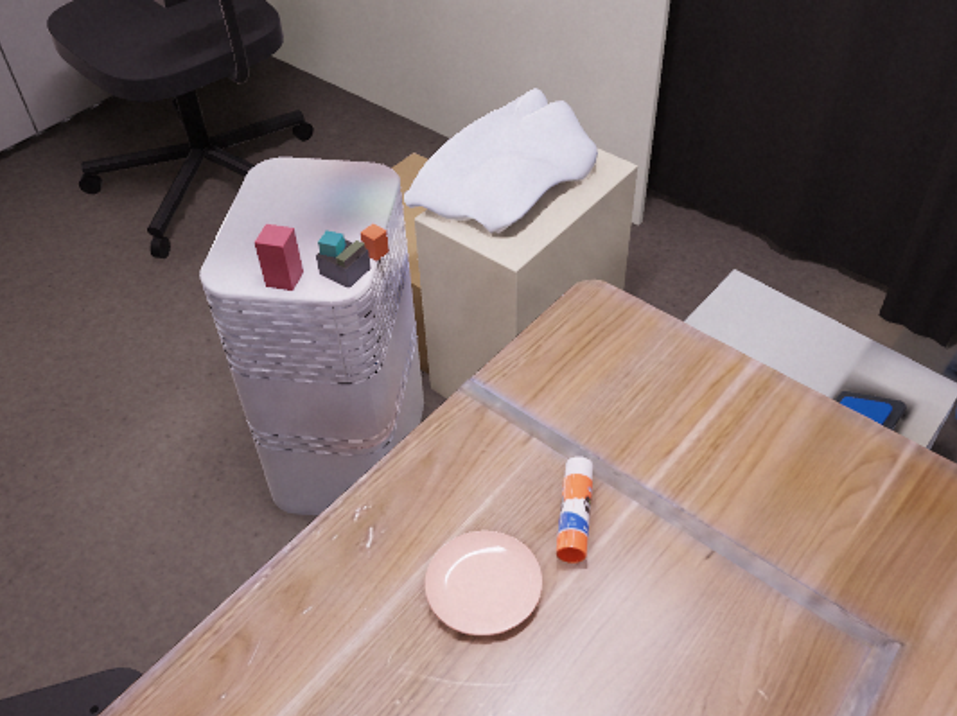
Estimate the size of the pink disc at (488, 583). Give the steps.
True size ≈ 9.9 cm
Edges: (425, 583), (542, 583)
Size in pixels = 542 - 425 = 117 px
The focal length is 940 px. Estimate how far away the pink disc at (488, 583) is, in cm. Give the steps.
Depth = focal length × true size / size in pixels = 940 × 9.9 / 117 = 79.5 cm
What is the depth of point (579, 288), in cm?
106.7
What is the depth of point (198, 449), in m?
1.983
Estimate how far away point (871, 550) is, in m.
0.840
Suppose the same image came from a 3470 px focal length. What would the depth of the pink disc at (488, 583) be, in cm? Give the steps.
Depth = focal length × true size / size in pixels = 3470 × 9.9 / 117 = 293.6 cm
